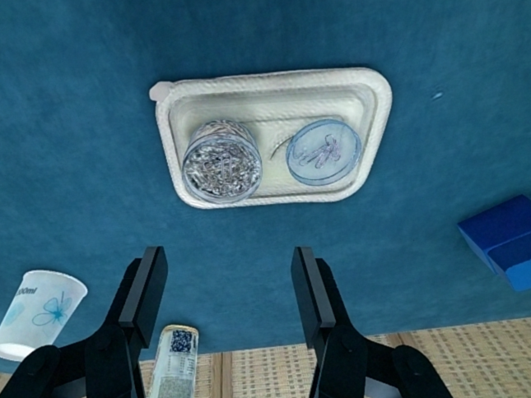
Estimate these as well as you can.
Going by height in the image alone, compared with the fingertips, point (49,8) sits higher.
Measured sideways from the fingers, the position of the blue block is 0.272 meters right.
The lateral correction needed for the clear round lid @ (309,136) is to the right.
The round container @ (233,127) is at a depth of 0.183 meters.
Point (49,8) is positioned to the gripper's left.
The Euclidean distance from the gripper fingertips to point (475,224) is 0.300 meters.
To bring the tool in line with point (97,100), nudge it left.
